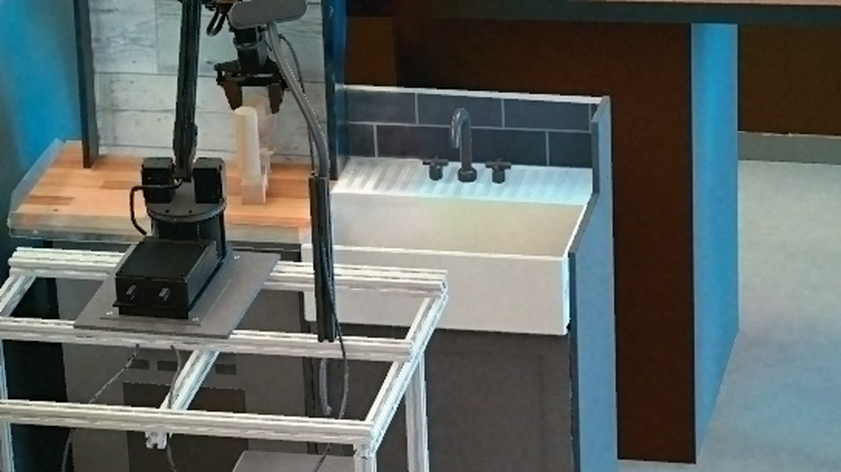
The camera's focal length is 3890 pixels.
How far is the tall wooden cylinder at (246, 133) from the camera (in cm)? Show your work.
Actual size: about 9.7 cm
Edge pixels: (245, 106), (249, 180)
Size in pixels = sqrt((249 - 245)^2 + (180 - 106)^2) = 74 px
Depth = focal length * actual size / size in pixels = 3890 * 9.7 / 74 = 509.9 cm
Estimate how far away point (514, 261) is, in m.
4.880
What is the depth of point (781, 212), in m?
6.294
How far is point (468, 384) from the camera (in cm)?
499.2
